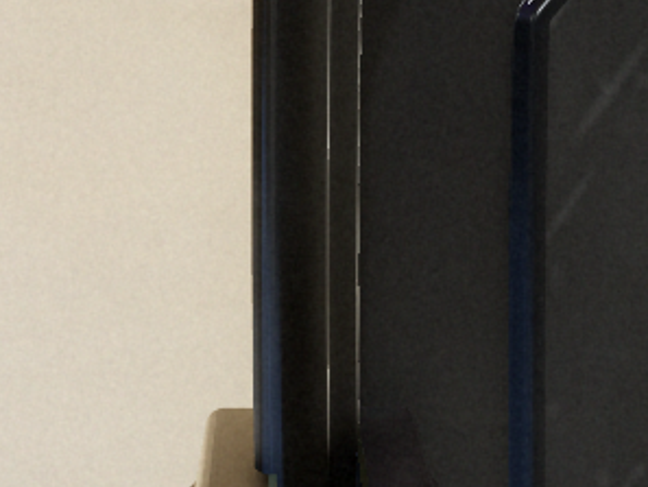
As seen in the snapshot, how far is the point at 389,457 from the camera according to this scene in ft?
0.420

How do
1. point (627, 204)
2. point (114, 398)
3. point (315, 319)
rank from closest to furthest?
point (315, 319) → point (627, 204) → point (114, 398)

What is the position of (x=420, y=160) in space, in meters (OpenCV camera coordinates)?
(0.012, -0.010, 0.169)

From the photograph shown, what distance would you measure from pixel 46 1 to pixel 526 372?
96 millimetres

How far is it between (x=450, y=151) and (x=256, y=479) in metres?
0.061

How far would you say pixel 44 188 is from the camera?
21.6 cm

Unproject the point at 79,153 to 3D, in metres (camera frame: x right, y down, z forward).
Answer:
(-0.039, -0.014, 0.217)

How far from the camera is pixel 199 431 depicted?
8.95 inches

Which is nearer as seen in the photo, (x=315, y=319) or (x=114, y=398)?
(x=315, y=319)

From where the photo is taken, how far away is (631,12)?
17.2 centimetres

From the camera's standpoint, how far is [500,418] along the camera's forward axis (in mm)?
176

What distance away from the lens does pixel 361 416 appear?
0.143 meters

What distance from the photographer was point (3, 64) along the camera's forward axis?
8.34 inches

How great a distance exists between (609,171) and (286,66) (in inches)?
2.67

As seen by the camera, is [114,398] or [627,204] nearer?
[627,204]

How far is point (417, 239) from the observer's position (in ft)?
0.557

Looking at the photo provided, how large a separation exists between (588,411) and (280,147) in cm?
7.5

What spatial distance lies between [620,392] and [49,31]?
0.104 metres

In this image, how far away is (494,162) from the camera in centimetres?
17.1

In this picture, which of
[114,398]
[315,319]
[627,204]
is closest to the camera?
[315,319]

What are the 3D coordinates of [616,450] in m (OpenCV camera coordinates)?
(0.038, 0.027, 0.179)
